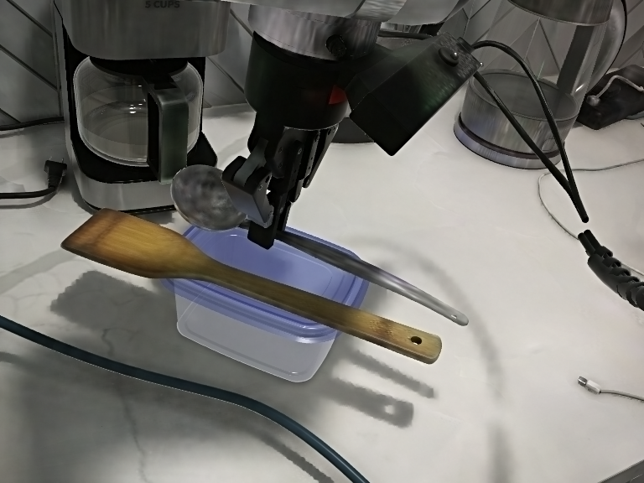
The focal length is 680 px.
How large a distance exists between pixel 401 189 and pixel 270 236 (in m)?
0.312

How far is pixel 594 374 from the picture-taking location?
2.016 ft

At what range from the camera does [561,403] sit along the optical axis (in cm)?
58.0

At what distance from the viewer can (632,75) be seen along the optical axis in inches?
43.86

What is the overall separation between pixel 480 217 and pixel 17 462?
545 millimetres

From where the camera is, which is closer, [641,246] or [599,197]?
[641,246]

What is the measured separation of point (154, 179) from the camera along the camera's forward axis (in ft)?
2.205

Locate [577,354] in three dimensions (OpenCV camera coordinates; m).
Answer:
(0.239, 0.105, 0.632)

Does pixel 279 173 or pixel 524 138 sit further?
pixel 524 138

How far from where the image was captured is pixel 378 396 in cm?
55.5

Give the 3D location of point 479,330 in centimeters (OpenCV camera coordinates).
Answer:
(14.8, 8.4, 63.7)

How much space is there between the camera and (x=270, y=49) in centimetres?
43.2

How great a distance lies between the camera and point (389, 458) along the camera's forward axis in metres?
0.509

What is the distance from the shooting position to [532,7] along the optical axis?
80.3cm

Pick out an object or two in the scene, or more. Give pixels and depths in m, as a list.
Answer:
- white cord (592, 386): 0.594 m
- black power cord (55, 173): 0.707 m
- blue cable (249, 404): 0.491 m
- wooden spatula (102, 233): 0.538 m

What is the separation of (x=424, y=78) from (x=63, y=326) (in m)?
0.355

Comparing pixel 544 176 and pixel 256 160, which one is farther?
pixel 544 176

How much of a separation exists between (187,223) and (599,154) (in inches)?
24.26
